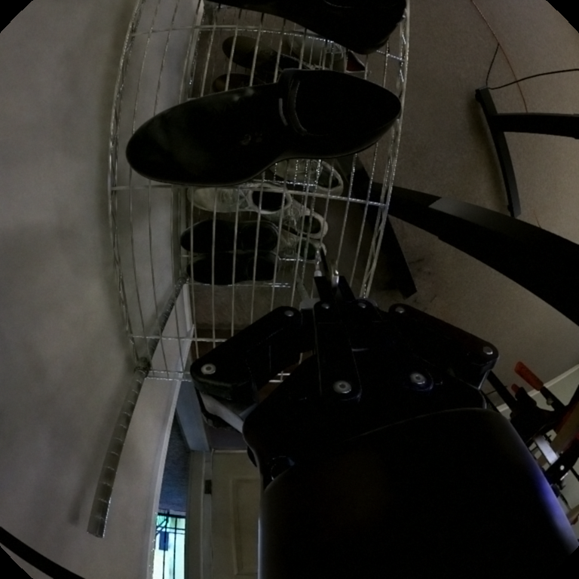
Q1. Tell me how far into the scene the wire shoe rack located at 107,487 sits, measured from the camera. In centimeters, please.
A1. about 21.4 centimetres

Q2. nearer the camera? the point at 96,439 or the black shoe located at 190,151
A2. the black shoe located at 190,151

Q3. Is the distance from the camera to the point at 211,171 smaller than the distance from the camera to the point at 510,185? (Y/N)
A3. Y

